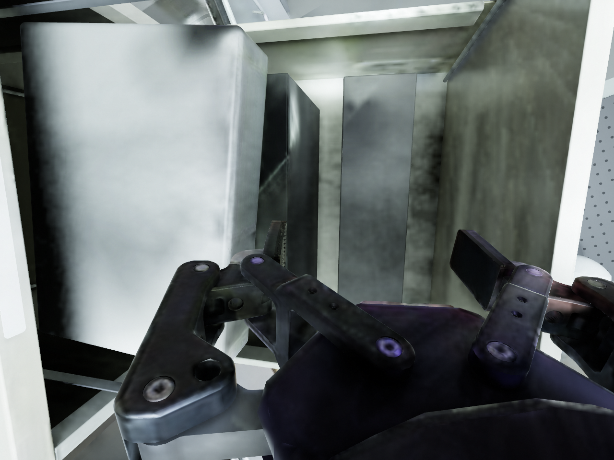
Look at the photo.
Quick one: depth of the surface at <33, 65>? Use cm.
26.6 cm.
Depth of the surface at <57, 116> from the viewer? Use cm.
26.9 cm.
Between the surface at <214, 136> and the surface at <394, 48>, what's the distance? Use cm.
21.7 cm.
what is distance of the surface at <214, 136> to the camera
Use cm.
24.2 cm.
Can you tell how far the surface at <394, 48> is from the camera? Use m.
0.328 m.
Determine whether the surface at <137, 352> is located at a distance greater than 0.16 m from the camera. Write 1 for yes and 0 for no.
0
